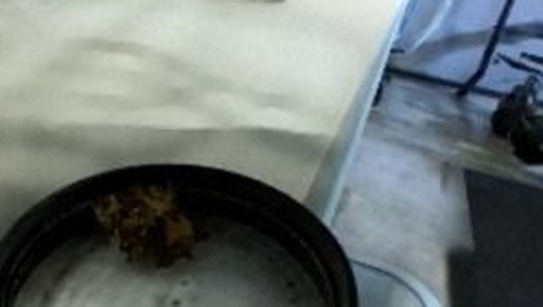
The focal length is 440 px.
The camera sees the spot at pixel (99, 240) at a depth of 8cm.
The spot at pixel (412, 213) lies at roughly 171cm from the camera.
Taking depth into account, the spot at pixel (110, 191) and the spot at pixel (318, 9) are 26cm apart.
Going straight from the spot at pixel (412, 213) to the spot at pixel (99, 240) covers 173cm.
